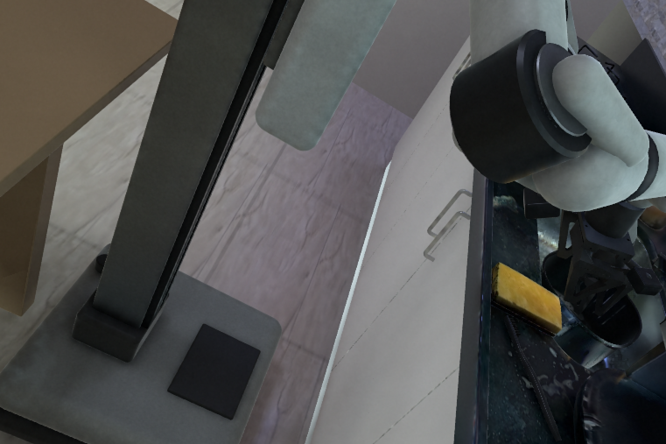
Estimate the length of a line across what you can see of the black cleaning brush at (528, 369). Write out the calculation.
Actual span ≈ 17.9 cm
Endpoints: (507, 315), (558, 442)
Apparent span = sqrt((558 - 507)^2 + (442 - 315)^2) = 137 px
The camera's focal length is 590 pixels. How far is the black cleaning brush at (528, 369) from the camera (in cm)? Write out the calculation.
Distance = focal length * actual span / apparent span = 590 * 17.9 / 137 = 77.1 cm
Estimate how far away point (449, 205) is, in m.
1.208
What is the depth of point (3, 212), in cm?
115.0
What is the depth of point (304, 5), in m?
0.690
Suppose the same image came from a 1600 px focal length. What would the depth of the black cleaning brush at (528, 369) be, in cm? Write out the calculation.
Distance = focal length * actual span / apparent span = 1600 * 17.9 / 137 = 209.1 cm
